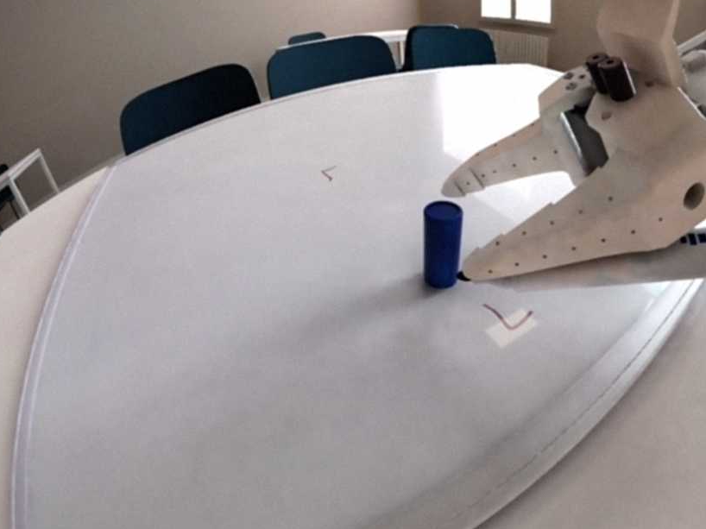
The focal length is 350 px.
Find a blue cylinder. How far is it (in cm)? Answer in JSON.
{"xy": [441, 225], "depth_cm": 13.3}
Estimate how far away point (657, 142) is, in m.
0.069
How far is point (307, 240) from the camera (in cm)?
19.5
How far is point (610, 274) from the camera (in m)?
0.098
